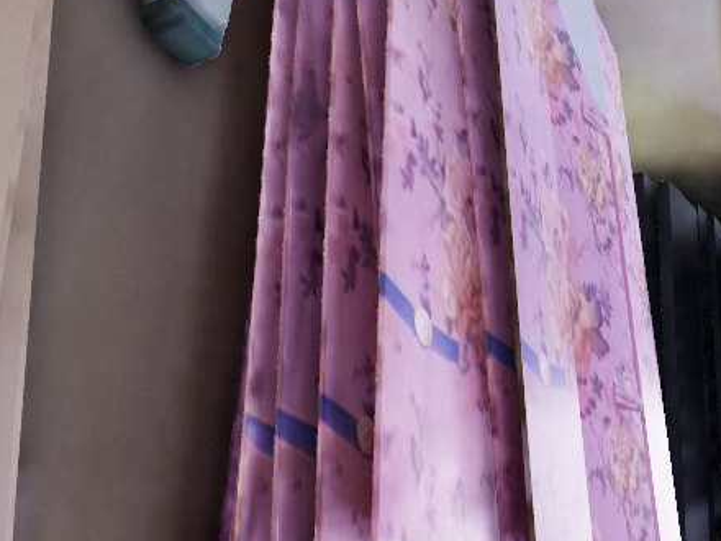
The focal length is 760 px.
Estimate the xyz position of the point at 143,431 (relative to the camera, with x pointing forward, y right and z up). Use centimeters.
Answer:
(22.3, -6.5, -4.9)

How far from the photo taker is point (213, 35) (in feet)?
0.83

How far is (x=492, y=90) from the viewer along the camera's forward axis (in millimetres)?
343

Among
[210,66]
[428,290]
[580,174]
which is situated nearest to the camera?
[428,290]

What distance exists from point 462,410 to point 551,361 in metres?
0.06

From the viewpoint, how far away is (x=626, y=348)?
1.261ft

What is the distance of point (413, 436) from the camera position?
219mm

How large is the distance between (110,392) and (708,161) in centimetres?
69.5

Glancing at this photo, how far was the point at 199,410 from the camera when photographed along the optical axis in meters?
0.25

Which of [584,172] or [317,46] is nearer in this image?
[317,46]

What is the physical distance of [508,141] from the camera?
30.8 centimetres

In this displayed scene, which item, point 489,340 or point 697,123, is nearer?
point 489,340

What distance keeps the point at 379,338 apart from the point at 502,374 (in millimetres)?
86

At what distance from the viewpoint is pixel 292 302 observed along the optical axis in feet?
0.77

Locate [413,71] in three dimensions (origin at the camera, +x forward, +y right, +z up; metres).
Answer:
(0.287, 0.019, 0.073)

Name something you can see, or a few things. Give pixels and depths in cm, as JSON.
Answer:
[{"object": "pink floral paper sheet", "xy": [574, 174], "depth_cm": 38.5}]

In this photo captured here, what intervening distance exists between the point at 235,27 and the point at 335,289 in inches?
4.60

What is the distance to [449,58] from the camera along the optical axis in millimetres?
321
